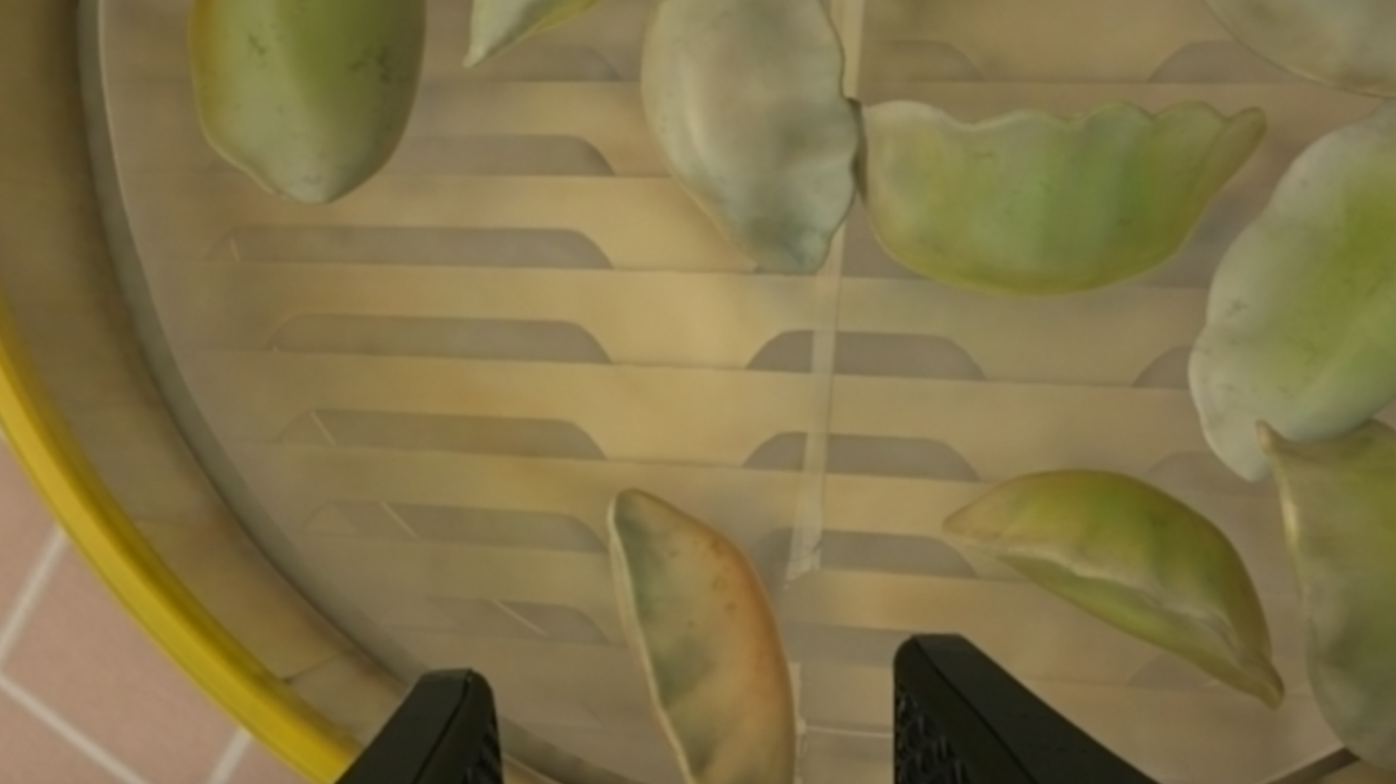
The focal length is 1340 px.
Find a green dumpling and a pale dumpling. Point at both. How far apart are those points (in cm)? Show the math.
Green dumpling: at (1053, 170), depth ≈ 16.0 cm
Pale dumpling: at (721, 746), depth ≈ 16.9 cm
Difference across the image ≈ 8.1 cm
Depth difference = 16.9 - 16.0 = 0.9 cm
Straight-line distance = sqrt(difference across the image^2 + depth difference^2) = sqrt(8.1^2 + 0.9^2) = 8.1 cm
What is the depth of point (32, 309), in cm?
18.0
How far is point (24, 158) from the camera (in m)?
0.189
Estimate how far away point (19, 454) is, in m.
0.167
